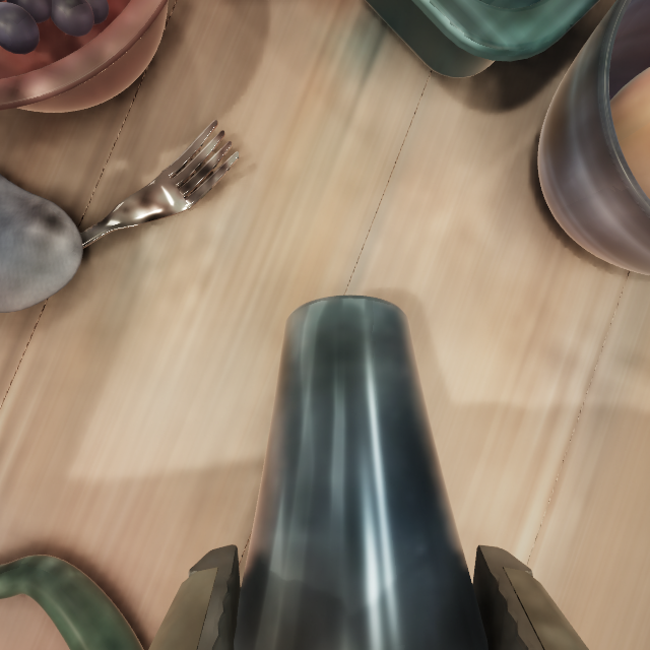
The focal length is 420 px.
Guess how far the dark grey cup at [386, 505] is from the lens.
0.110 meters

Estimate the distance from the camera to the metal utensil at [126, 213].
0.218 meters

How much distance separates the camera from the surface at [33, 127]?
0.227 meters

Does the surface at [435, 21] or the surface at [165, 30] sit farther from the camera?
the surface at [165, 30]

Depth comparison between the surface at [199, 649] and the surface at [462, 472]: which is farther?
the surface at [462, 472]

The surface at [517, 435] is it farther from camera than the surface at [332, 428]? (Y/N)
Y

